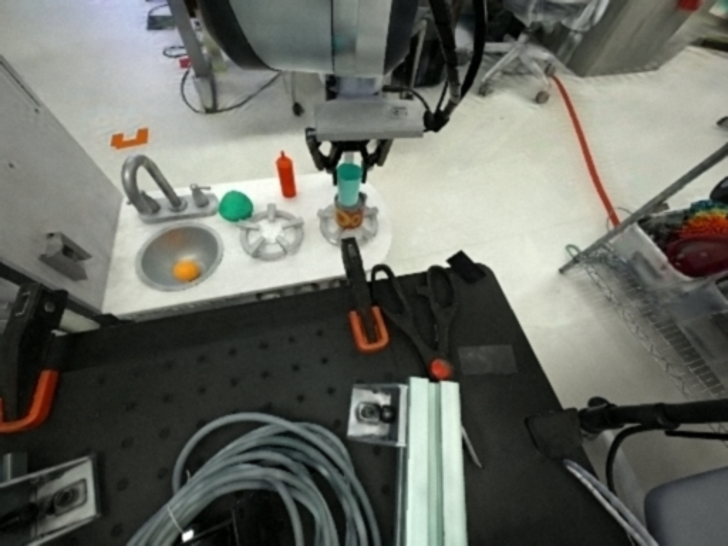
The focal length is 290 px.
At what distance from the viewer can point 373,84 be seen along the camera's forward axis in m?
0.36

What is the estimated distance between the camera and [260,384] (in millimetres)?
241

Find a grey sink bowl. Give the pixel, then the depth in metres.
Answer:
(178, 239), 0.639 metres

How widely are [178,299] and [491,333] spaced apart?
0.54 meters

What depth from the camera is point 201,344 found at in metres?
0.25

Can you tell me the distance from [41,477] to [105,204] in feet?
1.92

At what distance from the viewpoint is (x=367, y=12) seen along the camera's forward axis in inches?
8.73

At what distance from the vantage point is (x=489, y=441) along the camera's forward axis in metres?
0.25

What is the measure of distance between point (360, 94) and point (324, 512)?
0.41 m

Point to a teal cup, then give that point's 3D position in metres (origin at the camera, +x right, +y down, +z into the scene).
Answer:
(344, 185), at (-0.034, -0.157, 0.522)

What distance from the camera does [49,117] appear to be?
482 millimetres

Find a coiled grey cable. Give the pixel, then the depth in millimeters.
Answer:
(226, 471), 191 millimeters

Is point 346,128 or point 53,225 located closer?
point 346,128

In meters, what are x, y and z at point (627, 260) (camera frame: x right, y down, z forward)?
(0.951, -0.044, 1.048)

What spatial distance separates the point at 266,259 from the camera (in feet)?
1.95

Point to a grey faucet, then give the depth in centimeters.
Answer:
(131, 185), 48.2 centimeters

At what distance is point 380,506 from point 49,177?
653 mm

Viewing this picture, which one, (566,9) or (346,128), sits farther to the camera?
(566,9)

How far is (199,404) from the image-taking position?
23.0 cm

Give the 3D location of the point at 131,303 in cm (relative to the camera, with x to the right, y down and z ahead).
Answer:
(-42.7, 5.6, 53.4)

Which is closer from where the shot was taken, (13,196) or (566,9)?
(13,196)
